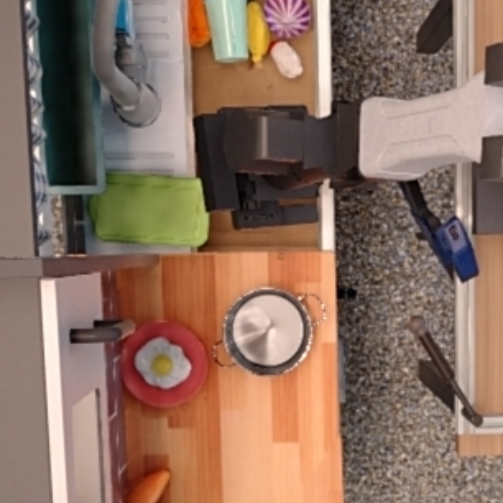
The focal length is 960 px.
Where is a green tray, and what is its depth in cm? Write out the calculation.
Pixel: (152, 198)
Edge pixels: (146, 243), (150, 174)
Span in the image = √((150 - 146)² + (243 - 174)²) = 69 px
Physical span ≈ 7.4 cm
Distance = focal length × physical span / span in the image = 960 × 7.4 / 69 = 103.0 cm
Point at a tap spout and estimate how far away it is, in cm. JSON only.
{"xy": [117, 83], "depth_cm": 87.2}
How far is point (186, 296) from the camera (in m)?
1.071
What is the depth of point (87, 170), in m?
0.997
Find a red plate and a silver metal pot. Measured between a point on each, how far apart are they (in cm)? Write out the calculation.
Red plate: at (130, 347), depth ≈ 106.0 cm
Silver metal pot: at (280, 344), depth ≈ 108.4 cm
Difference in the image plane ≈ 16.3 cm
Depth difference = 108.4 - 106.0 = 2.4 cm
Total distance = √(difference in the image plane² + depth difference²) = √(16.3² + 2.4²) = 16.5 cm
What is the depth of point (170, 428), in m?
1.084
